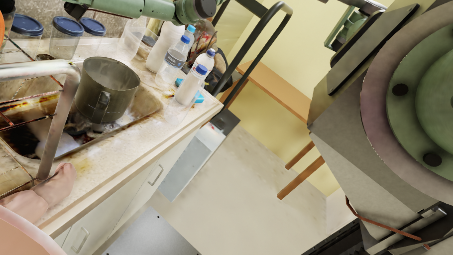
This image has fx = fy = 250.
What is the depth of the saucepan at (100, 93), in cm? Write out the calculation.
Actual span ≈ 21.6 cm
Endpoints: (88, 117), (118, 60)
Apparent span = √((118 - 88)² + (117 - 60)²) = 64 px
Depth = focal length × actual span / apparent span = 250 × 21.6 / 64 = 84.4 cm
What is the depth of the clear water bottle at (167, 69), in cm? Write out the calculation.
Actual span ≈ 18.8 cm
Endpoints: (158, 85), (184, 42)
Apparent span = √((184 - 158)² + (85 - 42)²) = 50 px
Depth = focal length × actual span / apparent span = 250 × 18.8 / 50 = 94.0 cm
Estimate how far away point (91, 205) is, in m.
0.48
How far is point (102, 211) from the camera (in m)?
0.71
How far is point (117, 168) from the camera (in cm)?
56.5
